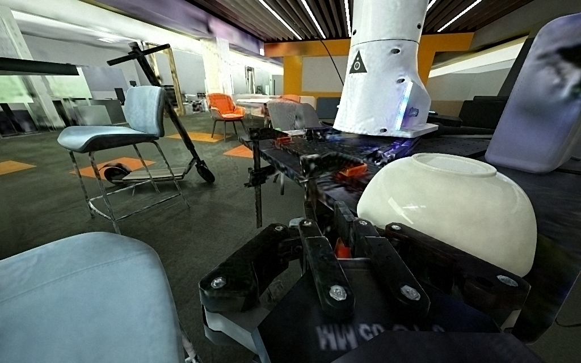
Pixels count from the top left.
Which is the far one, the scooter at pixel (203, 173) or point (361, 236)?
The scooter at pixel (203, 173)
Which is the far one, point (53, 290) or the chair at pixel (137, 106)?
The chair at pixel (137, 106)
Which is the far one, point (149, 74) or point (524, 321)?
Point (149, 74)
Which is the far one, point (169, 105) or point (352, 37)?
Point (169, 105)
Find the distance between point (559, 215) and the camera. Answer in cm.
19.8 cm
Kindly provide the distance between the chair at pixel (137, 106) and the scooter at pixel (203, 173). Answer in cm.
74.2 cm
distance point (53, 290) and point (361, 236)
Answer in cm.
44.1 cm
